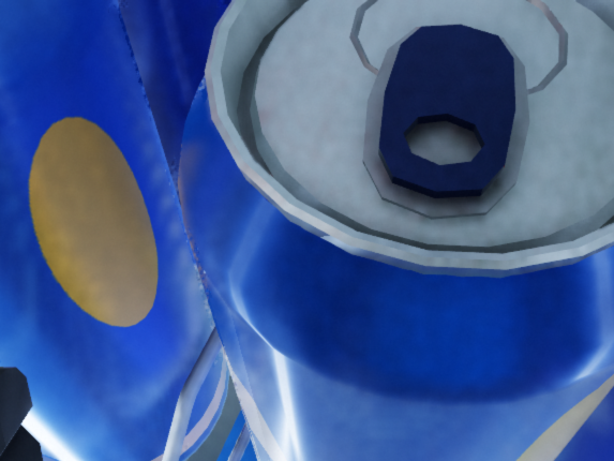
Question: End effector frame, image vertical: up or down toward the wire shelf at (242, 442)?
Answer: down

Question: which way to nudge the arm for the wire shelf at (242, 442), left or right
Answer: left

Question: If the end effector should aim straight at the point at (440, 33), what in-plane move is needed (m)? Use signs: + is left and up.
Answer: (-0.008, 0.035)

